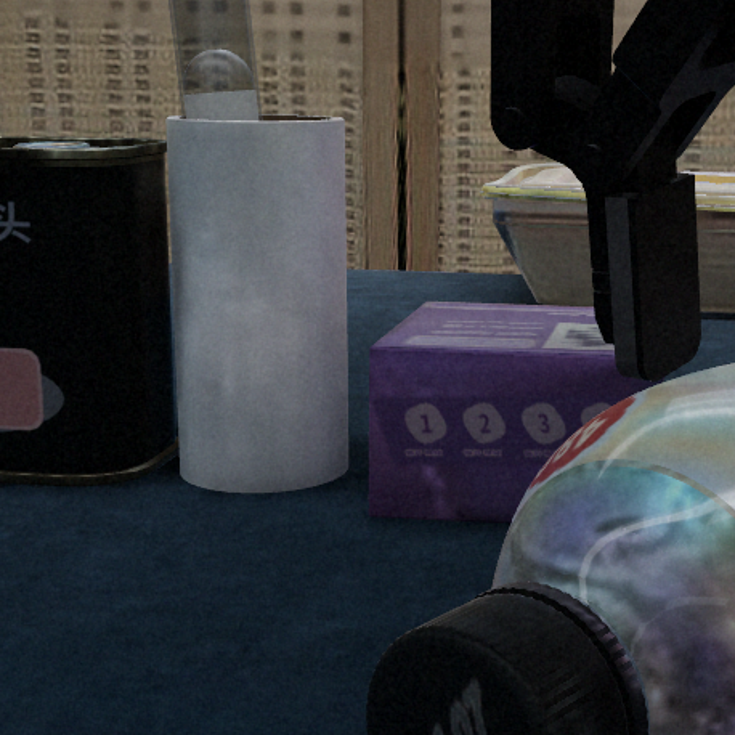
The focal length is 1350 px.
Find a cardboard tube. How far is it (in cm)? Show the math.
Position in the image: (227, 212)
Edges: (255, 120), (261, 492)
Apparent size = √((261 − 255)² + (492 − 120)²) = 372 px
True size ≈ 9.6 cm
Depth = focal length × true size ÷ apparent size = 1350 × 9.6 ÷ 372 = 34.8 cm
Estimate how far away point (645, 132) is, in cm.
24.2
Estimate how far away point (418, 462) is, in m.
0.332
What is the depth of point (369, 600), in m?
0.286
